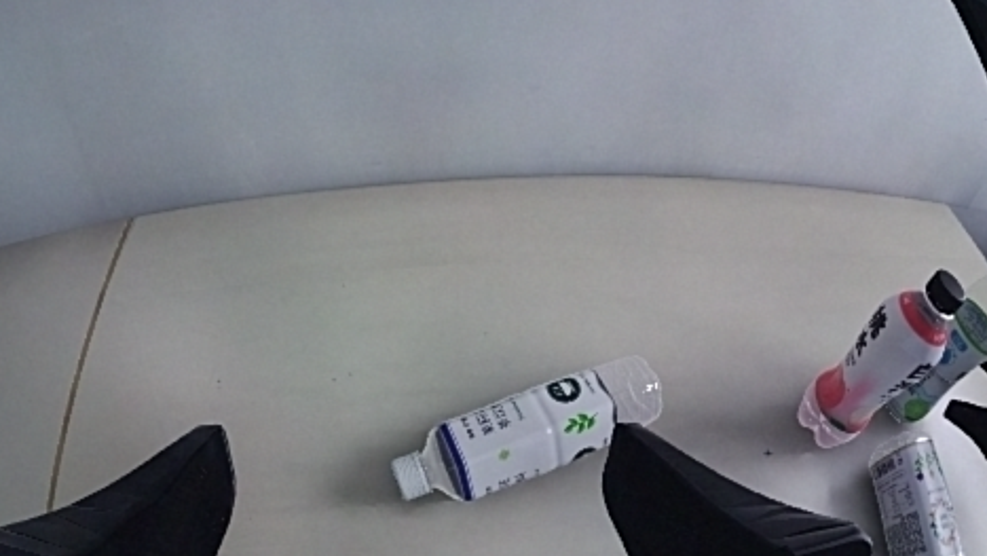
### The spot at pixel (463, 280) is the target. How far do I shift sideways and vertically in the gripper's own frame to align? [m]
0.046 m to the right; 0.065 m down

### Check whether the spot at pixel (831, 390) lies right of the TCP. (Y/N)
Y

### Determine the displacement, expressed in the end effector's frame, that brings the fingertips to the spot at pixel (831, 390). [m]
0.348 m to the right; 0.099 m down; 0.190 m forward

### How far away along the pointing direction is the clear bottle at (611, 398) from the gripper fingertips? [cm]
About 20.4 cm

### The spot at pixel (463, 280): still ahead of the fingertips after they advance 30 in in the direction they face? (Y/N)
N

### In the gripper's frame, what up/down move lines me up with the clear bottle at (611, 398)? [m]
0.101 m down

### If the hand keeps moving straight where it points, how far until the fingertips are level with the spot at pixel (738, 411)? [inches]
About 9.5 in

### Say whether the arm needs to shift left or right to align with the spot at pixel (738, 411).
Right

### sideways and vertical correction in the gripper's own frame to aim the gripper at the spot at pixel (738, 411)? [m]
0.288 m to the right; 0.143 m down

